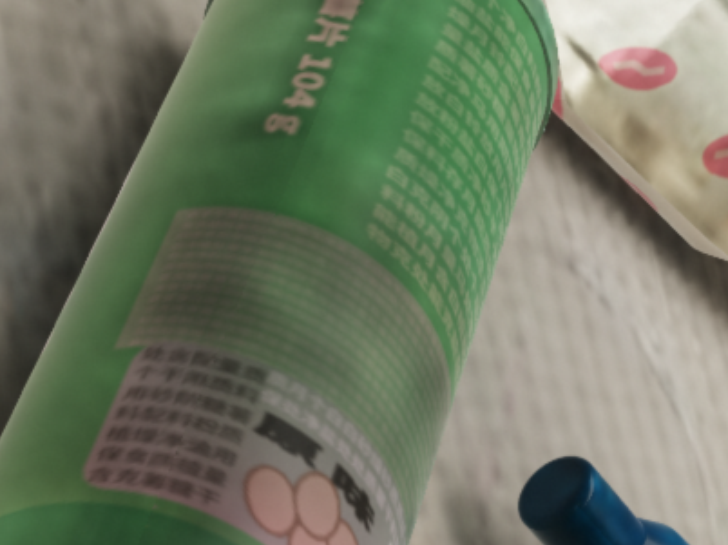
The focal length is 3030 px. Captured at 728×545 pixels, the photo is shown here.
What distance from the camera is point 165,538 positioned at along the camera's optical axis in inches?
16.20

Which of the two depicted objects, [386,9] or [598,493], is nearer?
[386,9]

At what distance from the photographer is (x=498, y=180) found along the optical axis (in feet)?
1.674

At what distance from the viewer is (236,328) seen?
1.461 feet

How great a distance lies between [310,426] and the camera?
0.438 m

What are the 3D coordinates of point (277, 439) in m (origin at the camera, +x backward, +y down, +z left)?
(-0.432, 0.024, 0.012)

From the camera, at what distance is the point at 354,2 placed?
51.2 cm

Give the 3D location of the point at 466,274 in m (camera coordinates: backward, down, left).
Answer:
(-0.490, 0.000, -0.017)

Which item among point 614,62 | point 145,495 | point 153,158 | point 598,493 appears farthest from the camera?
point 614,62

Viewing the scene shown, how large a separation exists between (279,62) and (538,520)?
0.127 m

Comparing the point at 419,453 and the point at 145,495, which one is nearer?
the point at 145,495

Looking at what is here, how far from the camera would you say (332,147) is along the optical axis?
481 millimetres

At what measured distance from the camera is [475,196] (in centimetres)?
49.9

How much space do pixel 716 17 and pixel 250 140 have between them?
0.803 ft

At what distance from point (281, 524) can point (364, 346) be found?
42 mm

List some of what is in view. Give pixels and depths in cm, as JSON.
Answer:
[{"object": "wrapped snack", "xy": [678, 66], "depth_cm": 69.3}, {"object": "green chip can", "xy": [297, 160], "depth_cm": 47.7}]

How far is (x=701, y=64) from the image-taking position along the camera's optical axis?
0.698 meters

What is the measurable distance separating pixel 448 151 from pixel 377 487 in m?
0.074
